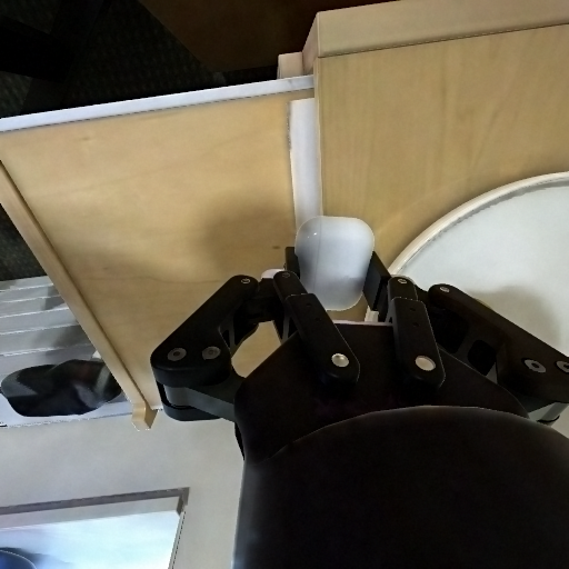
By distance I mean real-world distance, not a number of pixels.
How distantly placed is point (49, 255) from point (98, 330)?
93 mm

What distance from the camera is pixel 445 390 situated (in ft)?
0.251

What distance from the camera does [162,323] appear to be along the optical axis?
11.76 inches

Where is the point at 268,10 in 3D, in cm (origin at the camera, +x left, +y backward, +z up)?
(2.1, -35.1, 36.3)

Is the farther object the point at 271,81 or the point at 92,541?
the point at 92,541

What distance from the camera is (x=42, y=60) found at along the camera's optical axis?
1.911 feet

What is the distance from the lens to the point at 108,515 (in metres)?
0.365

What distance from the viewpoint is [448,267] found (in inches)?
8.86

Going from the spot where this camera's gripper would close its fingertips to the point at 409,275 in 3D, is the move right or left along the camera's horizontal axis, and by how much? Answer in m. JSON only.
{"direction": "right", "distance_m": 0.079}

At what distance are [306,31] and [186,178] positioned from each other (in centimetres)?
42.4

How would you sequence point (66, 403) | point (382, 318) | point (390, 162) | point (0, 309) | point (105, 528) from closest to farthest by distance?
point (382, 318)
point (390, 162)
point (105, 528)
point (66, 403)
point (0, 309)

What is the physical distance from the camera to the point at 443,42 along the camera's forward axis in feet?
0.514

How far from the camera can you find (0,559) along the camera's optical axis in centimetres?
38.1

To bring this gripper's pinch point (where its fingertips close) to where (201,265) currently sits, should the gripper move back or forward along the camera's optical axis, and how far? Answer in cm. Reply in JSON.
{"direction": "forward", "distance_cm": 9.1}

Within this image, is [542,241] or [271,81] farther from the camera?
[542,241]

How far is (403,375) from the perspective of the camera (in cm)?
7.6

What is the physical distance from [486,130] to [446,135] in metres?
0.027

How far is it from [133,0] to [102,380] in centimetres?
89.5

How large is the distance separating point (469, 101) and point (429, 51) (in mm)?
42

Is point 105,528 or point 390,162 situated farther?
point 105,528

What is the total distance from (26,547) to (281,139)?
669mm

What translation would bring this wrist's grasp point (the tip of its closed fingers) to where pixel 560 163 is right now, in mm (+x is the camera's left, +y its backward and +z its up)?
(-174, -21, 73)

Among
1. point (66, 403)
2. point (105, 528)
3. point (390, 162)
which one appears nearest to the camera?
point (390, 162)

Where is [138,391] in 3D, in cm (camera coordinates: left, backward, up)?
(19.4, -35.0, -14.2)

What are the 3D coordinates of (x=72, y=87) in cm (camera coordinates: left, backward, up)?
(55.7, -69.6, 51.9)

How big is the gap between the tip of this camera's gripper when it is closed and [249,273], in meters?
0.117

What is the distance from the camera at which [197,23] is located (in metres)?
0.369
